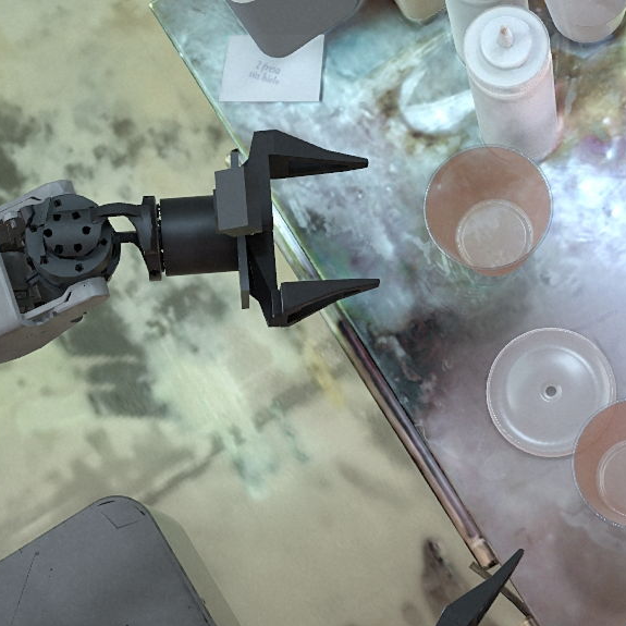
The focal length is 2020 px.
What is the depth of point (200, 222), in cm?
145.2
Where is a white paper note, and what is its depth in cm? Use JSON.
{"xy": [244, 66], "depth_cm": 160.6}
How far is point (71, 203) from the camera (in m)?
1.45
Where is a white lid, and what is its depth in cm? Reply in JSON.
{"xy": [524, 385], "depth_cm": 153.2}
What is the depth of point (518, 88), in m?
1.39
